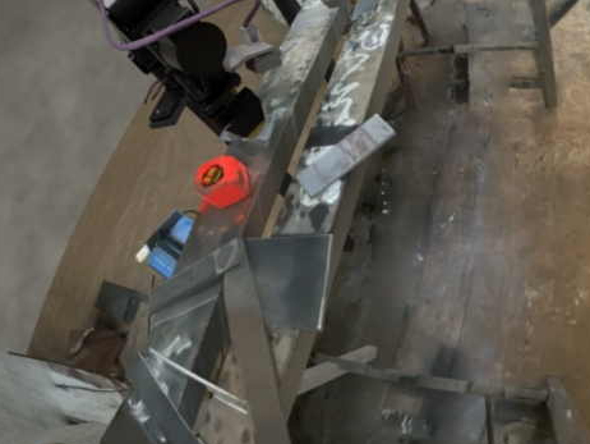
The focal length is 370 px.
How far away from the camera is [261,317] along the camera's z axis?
376 millimetres

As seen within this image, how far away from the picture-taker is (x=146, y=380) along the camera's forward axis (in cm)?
42.4

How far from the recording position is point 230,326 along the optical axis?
391mm

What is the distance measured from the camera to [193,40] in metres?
0.328

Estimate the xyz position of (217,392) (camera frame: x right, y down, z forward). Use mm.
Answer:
(-82, 180, 363)

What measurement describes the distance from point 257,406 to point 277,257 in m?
0.159

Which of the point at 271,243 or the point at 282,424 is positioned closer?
the point at 282,424

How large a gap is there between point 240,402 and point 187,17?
1.236ft

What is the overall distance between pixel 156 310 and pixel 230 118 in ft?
0.882

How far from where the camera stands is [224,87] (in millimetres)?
442

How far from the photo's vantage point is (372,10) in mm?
522

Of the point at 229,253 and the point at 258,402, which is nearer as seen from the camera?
the point at 258,402

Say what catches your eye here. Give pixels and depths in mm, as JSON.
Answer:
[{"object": "dark plate", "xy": [305, 273], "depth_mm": 379}, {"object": "red tape measure", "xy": [220, 184], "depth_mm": 457}, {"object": "gray plate", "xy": [368, 143], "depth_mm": 410}]

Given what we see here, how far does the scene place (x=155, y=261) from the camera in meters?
1.406

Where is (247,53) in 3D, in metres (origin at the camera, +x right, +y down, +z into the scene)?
(-0.064, -0.215, 0.445)

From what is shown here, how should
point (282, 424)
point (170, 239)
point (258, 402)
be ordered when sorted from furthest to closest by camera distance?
point (170, 239) → point (258, 402) → point (282, 424)

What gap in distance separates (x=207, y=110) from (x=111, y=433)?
44.6cm

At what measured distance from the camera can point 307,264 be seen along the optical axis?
1.257 feet
